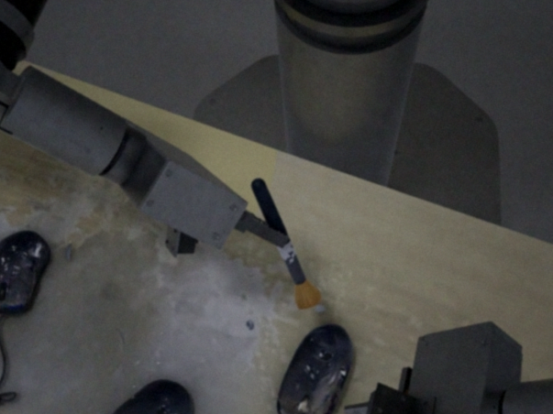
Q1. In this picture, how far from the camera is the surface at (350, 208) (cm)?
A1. 80.7 centimeters.

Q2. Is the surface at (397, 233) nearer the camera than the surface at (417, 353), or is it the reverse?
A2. The surface at (417, 353).

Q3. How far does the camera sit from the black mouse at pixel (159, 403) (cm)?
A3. 69.8 centimeters.

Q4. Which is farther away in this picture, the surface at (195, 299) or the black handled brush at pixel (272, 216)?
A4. The surface at (195, 299).

